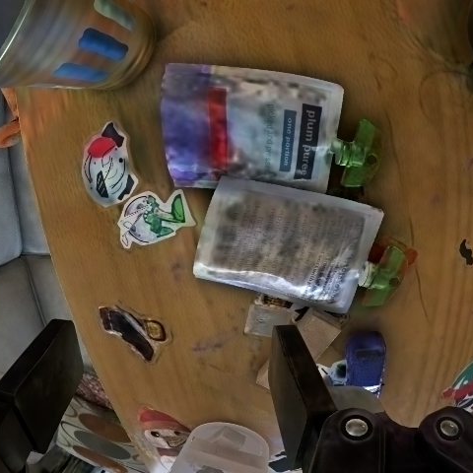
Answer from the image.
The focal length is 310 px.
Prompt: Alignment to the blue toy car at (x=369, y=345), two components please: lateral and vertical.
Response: Right by 12 cm, down by 6 cm

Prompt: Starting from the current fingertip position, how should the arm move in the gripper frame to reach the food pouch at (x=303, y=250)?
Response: Right by 7 cm, up by 0 cm, forward by 8 cm

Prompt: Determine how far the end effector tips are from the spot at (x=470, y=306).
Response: 22 cm

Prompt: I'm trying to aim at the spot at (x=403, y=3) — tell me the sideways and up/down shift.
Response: Right by 14 cm, up by 17 cm

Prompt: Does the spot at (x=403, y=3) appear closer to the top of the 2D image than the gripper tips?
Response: Yes

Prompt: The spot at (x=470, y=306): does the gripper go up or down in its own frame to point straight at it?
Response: Down

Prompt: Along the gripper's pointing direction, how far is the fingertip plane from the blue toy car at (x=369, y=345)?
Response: 8 cm

